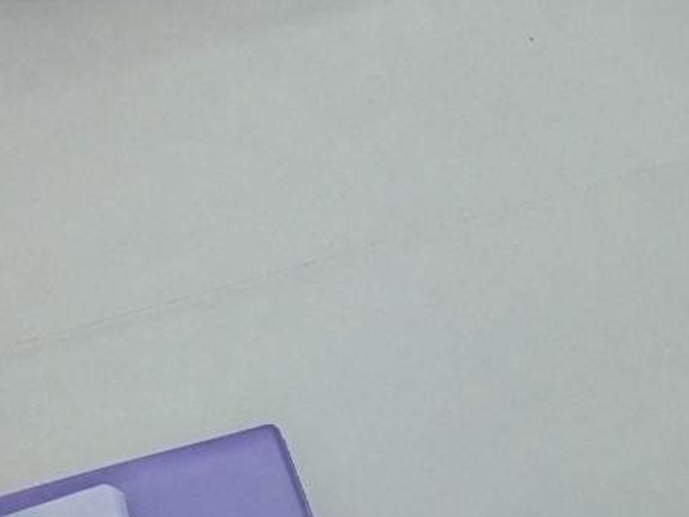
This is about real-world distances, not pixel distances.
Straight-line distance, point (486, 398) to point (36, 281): 16 centimetres.
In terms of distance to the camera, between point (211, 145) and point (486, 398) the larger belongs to point (211, 145).
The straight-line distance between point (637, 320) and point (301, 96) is 16 centimetres.
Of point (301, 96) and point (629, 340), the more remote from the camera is point (301, 96).
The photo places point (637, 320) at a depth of 37 centimetres.
